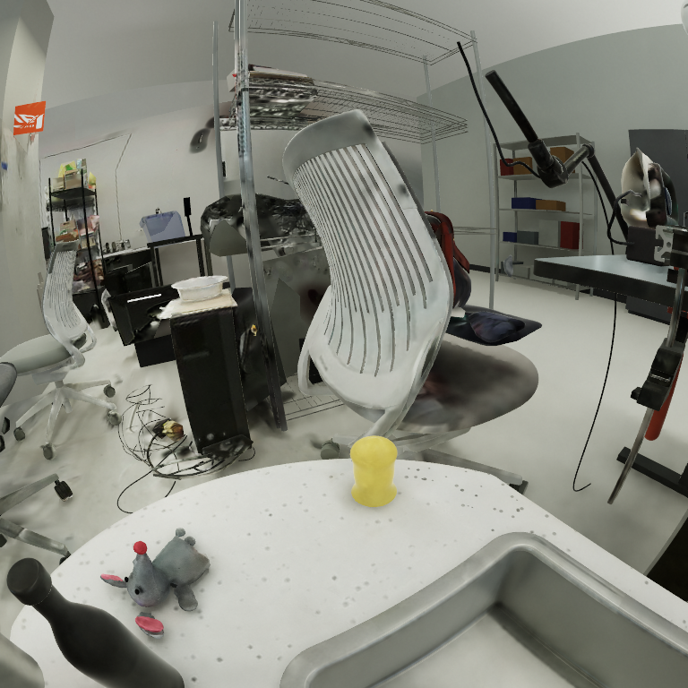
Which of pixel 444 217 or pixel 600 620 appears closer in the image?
pixel 600 620

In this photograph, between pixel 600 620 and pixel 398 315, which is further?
pixel 398 315

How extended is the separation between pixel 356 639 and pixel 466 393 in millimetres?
519

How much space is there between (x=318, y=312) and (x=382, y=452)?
2.303 feet

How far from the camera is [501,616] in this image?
0.596 ft

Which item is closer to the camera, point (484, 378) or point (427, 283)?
point (427, 283)

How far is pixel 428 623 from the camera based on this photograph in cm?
15.0

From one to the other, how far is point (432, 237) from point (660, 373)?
0.34 m

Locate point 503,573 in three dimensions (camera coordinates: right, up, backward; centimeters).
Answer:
(10.8, -15.6, -18.1)

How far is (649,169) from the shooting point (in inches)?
11.70

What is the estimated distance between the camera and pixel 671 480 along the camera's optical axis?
27.70 inches

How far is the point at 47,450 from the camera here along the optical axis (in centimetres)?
104.9

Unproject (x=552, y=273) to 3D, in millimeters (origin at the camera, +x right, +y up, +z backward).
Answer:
(201, 68, -287)

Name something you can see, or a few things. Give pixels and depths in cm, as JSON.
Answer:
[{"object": "swivel chair", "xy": [32, 540], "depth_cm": 55.3}, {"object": "black computer", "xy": [222, 399], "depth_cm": 112.5}, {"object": "yellow cylinder", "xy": [373, 479], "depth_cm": 22.4}, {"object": "black bottle", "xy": [124, 659], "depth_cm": 7.1}]

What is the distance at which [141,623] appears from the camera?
124 millimetres

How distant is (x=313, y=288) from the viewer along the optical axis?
62.36 inches

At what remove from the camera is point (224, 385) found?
3.653ft

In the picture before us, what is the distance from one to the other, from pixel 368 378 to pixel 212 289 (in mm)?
823
